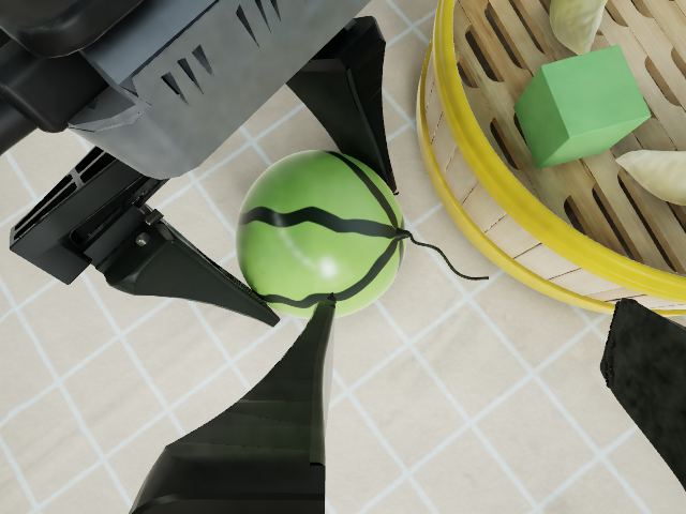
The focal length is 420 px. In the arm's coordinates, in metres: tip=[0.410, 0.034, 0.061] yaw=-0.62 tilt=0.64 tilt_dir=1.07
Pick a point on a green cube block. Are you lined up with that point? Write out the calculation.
Green cube block: pixel (562, 118)
Where the gripper would land if lowered vertically: (428, 334)
Gap right in the picture ~ 0.047 m
Gap up in the picture ~ 0.086 m
Picture right, in the arm's axes = (cos(yaw), sin(yaw)) = (cos(-0.62), sin(-0.62)) = (0.814, -0.581)
Picture up, in the arm's axes = (-sin(yaw), cos(yaw)) = (0.581, 0.814)
Move = gap right * picture right + gap up * picture up = 0.047 * (0.814, -0.581) + 0.086 * (0.581, 0.814) = (0.088, 0.043) m
Target = tip + move = (0.410, 0.034) + (0.088, 0.043) = (0.498, 0.077) m
Distance to move = sqrt(0.088**2 + 0.043**2) = 0.098 m
Lined up (within 0.02 m)? 0.098 >= 0.02, so no
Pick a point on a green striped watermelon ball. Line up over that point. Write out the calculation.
Green striped watermelon ball: pixel (311, 232)
Where the gripper would land if lowered vertically: (428, 334)
Gap right in the picture ~ -0.052 m
Gap up in the picture ~ 0.033 m
Picture right, in the arm's axes = (cos(yaw), sin(yaw)) = (cos(-0.62), sin(-0.62)) = (0.814, -0.581)
Picture up, in the arm's axes = (-sin(yaw), cos(yaw)) = (0.581, 0.814)
Move = gap right * picture right + gap up * picture up = -0.052 * (0.814, -0.581) + 0.033 * (0.581, 0.814) = (-0.023, 0.057) m
Target = tip + move = (0.410, 0.034) + (-0.023, 0.057) = (0.387, 0.091) m
Distance to move = sqrt((-0.023)**2 + 0.057**2) = 0.061 m
Lined up already (within 0.02 m)? 0.061 >= 0.02, so no
